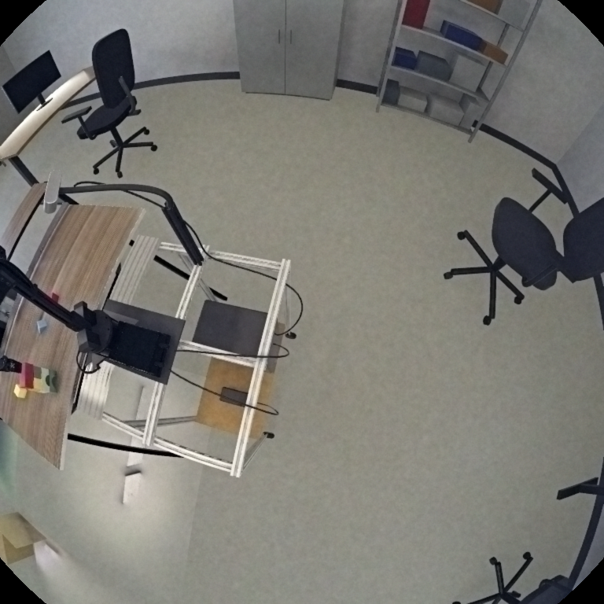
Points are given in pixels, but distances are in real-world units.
* **the spot at 63,435 to the spot at 100,186 straight line:** 618 millimeters.
* **camera-to-spot at 179,231 distance:** 493 millimeters.
* **distance camera to the spot at 225,318:** 846 millimeters.
* **3D dist the spot at 179,231 to the spot at 98,186:** 189 millimeters.
* **the spot at 253,314 distance from viewpoint:** 855 millimeters.
* **the spot at 220,419 distance from the spot at 253,314:** 495 millimeters.
